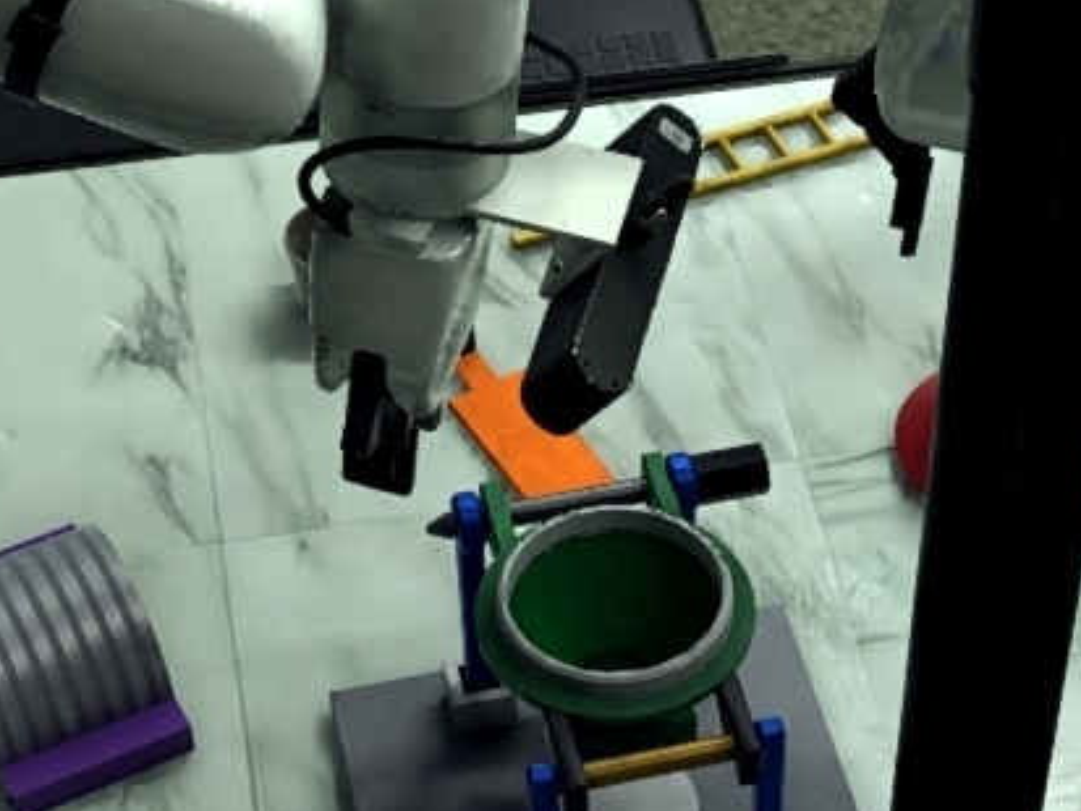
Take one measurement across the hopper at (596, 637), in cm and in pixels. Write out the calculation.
Real size ≈ 12.2 cm
Opposite edges: (484, 660), (755, 606)
Size in the image = √((755 − 484)² + (660 − 606)²) = 276 px
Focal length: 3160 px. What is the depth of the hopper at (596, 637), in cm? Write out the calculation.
Depth = focal length × real size ÷ size in the image = 3160 × 12.2 ÷ 276 = 139.7 cm
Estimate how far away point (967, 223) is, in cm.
74.8
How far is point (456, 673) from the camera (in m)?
1.523
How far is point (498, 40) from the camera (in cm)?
120.4
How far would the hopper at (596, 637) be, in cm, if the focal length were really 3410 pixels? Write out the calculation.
Depth = focal length × real size ÷ size in the image = 3410 × 12.2 ÷ 276 = 150.7 cm
